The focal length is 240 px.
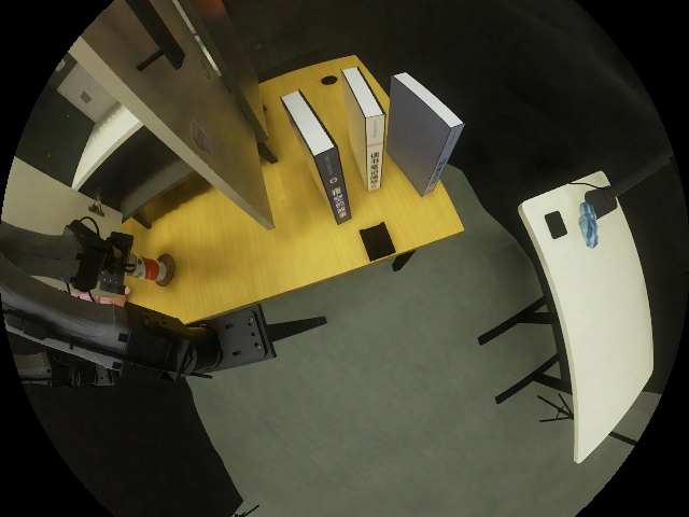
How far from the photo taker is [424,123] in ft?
1.177

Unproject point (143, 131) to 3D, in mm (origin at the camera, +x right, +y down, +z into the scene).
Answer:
(-690, -435, 529)

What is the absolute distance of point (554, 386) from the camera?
800 mm

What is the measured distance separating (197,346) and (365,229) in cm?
41.3

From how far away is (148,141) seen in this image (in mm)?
553

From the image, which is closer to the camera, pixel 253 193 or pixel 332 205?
pixel 253 193

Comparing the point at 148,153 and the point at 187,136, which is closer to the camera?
the point at 187,136

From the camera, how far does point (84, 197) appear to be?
0.341 m

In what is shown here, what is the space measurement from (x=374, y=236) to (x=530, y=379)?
1427mm

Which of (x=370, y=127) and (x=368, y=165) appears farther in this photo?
(x=368, y=165)

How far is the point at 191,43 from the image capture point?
0.194 metres

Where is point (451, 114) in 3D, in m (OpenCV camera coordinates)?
(0.175, -0.235, 0.313)

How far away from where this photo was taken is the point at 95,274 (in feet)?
0.751

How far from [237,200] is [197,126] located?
11.9 centimetres

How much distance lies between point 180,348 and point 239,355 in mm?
88

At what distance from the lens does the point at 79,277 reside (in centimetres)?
19.5

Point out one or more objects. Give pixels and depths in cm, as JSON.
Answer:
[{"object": "grey-blue book", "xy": [410, 110], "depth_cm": 37.0}, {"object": "white book", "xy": [356, 99], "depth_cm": 34.0}, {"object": "dark book", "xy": [303, 116], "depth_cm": 31.3}]

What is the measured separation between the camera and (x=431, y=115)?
329 mm
